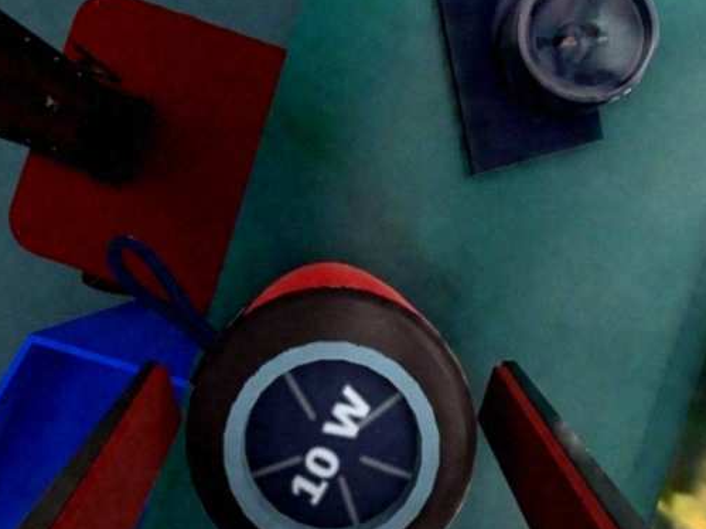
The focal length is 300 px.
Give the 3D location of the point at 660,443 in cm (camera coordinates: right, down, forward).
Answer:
(16.1, 9.3, 18.6)

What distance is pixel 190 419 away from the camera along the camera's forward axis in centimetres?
7.2

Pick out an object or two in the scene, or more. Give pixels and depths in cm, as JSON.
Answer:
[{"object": "red speaker", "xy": [341, 412], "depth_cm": 7.4}]

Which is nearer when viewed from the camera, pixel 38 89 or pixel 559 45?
pixel 559 45

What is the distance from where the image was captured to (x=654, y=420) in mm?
184

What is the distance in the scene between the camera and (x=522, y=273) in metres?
0.17

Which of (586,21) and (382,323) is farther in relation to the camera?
(586,21)

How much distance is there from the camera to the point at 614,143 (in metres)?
0.17

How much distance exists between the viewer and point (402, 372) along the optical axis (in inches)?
2.89

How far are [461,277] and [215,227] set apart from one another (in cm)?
51.2

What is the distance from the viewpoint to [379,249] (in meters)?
0.16

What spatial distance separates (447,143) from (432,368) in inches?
4.99

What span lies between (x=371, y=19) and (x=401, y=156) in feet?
0.24

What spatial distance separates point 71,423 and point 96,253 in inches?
14.42

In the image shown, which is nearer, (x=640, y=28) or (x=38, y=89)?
(x=640, y=28)

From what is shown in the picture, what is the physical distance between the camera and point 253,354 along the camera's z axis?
7.0cm

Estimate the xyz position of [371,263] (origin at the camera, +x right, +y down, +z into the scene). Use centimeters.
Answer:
(0.8, -0.2, 16.1)

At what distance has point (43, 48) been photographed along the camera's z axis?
33.1 cm
